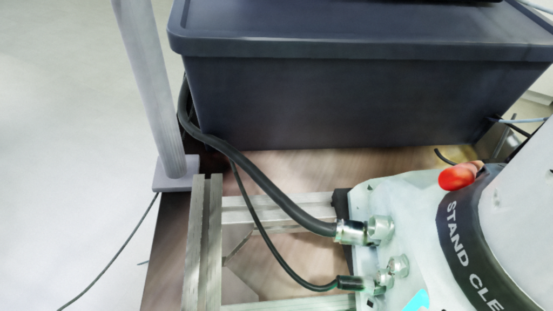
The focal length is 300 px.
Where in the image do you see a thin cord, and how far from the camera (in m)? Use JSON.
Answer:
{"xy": [303, 282], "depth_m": 0.275}

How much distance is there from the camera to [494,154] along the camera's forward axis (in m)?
0.507

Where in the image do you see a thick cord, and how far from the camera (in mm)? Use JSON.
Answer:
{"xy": [317, 228], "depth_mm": 306}

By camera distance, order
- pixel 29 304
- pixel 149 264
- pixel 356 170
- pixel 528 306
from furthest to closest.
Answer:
pixel 29 304 → pixel 356 170 → pixel 149 264 → pixel 528 306

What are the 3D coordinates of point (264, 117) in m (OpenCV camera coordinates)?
(-0.016, -0.053, 0.416)

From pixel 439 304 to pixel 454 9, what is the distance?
1.299ft

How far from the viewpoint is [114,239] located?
1191mm

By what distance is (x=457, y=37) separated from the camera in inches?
13.78

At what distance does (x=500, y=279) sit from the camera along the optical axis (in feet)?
0.541

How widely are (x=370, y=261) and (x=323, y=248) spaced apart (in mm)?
83

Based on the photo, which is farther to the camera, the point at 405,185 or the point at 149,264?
the point at 149,264

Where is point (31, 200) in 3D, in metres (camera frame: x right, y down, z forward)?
(-1.036, 0.190, 1.272)

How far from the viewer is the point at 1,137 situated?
1.484m

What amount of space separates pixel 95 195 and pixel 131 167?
19.5 centimetres

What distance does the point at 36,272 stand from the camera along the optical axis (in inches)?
42.76

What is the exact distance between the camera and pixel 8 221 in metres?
1.204

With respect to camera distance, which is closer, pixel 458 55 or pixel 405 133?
pixel 458 55

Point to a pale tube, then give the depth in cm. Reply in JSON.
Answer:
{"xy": [537, 6], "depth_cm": 33.9}

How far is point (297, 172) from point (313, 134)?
2.47 inches

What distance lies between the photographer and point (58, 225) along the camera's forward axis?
1.209 meters
